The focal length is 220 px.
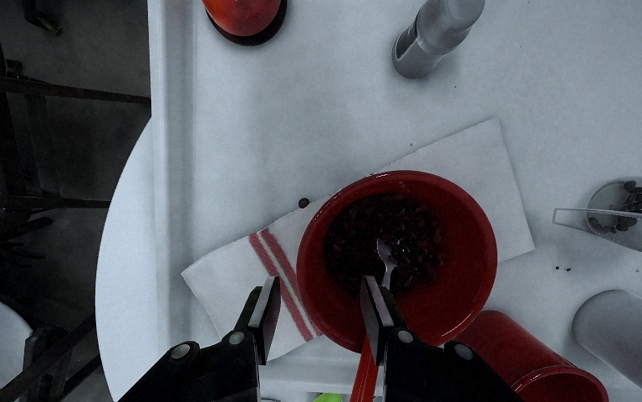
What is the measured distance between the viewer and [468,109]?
21.2 centimetres

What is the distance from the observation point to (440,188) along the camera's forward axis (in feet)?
0.55

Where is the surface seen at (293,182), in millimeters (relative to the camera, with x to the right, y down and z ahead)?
(-28, -19, 224)

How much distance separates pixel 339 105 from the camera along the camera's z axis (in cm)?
21.0

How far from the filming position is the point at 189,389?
74 millimetres

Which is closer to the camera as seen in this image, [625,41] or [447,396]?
[447,396]

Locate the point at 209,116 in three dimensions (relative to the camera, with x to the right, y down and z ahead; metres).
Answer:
(-0.107, -0.080, 0.211)

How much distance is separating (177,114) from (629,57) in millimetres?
417

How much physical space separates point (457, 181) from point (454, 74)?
10.0cm

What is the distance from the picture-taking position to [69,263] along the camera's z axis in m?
1.02

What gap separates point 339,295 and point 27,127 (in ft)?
4.77

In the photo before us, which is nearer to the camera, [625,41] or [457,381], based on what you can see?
[457,381]

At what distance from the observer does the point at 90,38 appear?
84.3 centimetres

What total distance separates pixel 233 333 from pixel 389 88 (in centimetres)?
22.2

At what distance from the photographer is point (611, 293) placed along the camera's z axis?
0.804 feet

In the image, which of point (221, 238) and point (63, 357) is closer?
point (221, 238)

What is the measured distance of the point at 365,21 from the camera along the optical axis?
0.20 meters
